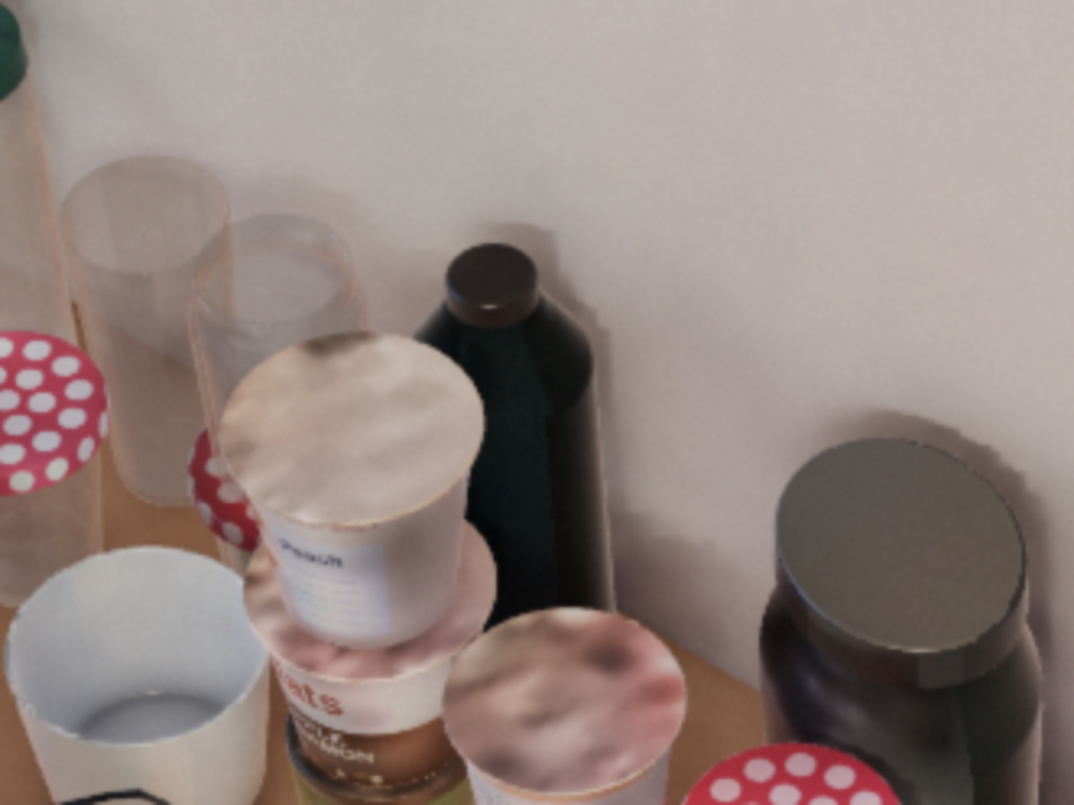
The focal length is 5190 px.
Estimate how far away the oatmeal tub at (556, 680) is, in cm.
183.9
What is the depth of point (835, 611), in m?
1.752
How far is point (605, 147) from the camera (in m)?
1.871
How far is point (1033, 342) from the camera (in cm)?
177.6
